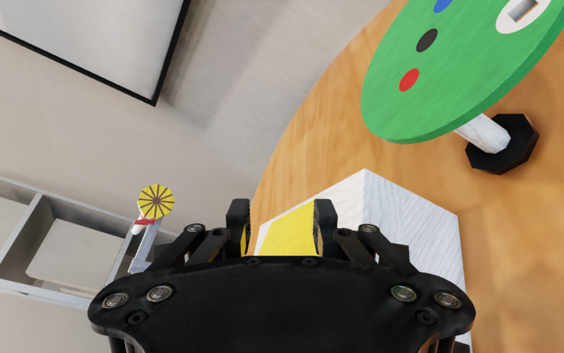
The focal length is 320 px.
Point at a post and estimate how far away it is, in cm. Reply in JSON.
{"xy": [518, 134], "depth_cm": 19.5}
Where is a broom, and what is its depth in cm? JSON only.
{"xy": [161, 196], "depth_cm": 27.4}
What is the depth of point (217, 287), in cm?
8.0
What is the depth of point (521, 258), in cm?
17.3
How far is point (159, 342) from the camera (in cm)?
6.4
